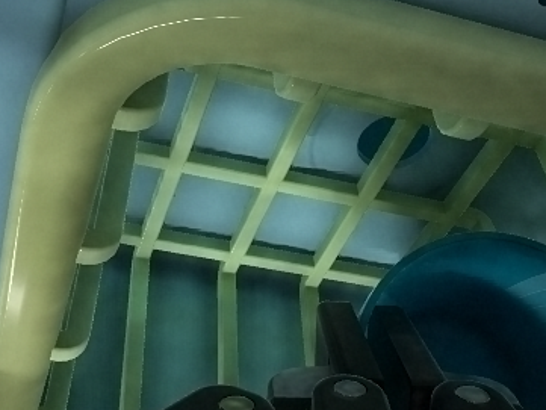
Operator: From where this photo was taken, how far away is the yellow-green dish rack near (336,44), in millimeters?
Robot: 94 millimeters.
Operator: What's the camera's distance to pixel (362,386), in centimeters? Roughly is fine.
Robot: 13 centimeters.
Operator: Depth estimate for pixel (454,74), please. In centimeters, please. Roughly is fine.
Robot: 10 centimeters.
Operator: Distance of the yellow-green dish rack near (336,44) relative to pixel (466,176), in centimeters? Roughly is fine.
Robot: 12 centimeters.
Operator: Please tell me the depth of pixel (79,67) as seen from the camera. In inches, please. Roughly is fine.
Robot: 4 inches.
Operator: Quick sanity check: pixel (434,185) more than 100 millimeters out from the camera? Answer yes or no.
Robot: Yes.
